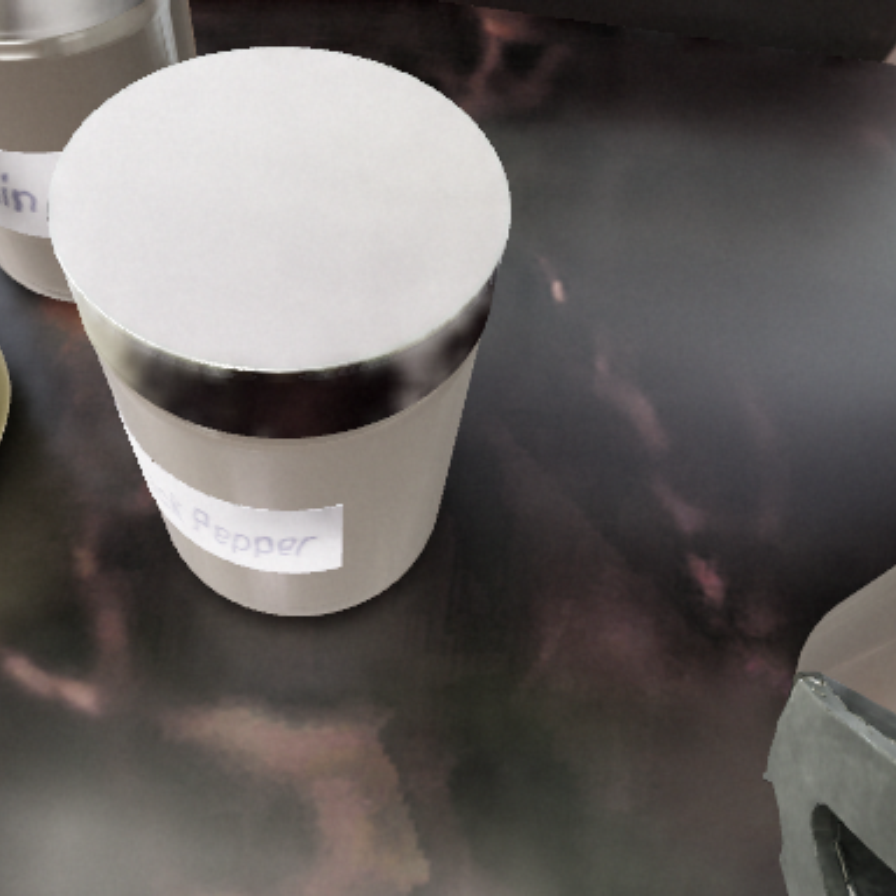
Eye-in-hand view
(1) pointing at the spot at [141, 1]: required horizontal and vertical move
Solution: left by 6.3 centimeters; up by 7.1 centimeters
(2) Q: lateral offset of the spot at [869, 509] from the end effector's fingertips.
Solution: right by 14.0 centimeters
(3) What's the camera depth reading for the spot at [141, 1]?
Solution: ~19.8 centimeters
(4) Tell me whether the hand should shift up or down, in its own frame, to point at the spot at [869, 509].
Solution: down
